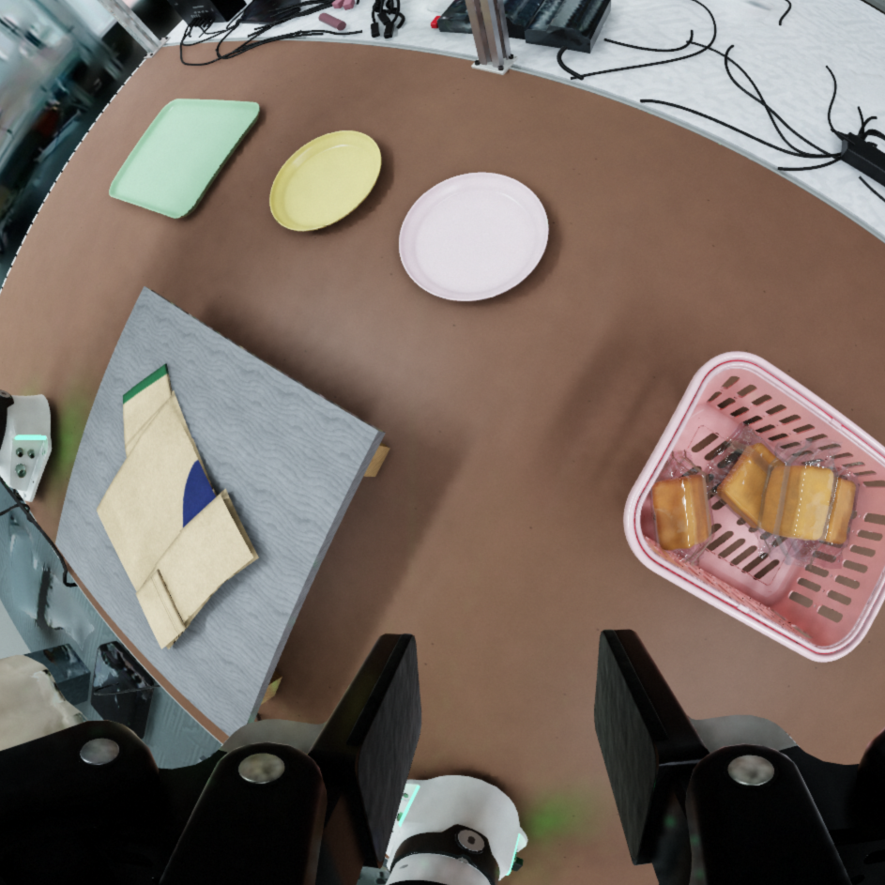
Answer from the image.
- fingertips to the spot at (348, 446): Left 15.9 cm, up 2.7 cm, forward 37.0 cm.
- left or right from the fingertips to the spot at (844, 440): Right.
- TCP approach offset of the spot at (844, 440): 29.3 cm.
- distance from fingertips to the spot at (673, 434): 32.8 cm.
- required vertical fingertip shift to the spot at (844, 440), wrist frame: Up 3.4 cm.
